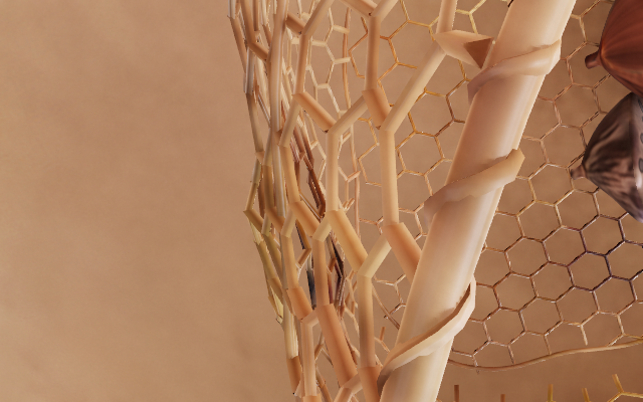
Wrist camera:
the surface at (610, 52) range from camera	45.2 cm
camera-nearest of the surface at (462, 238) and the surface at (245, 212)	the surface at (462, 238)
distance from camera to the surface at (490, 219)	7.6 cm
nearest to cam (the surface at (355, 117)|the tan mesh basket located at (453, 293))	the tan mesh basket located at (453, 293)
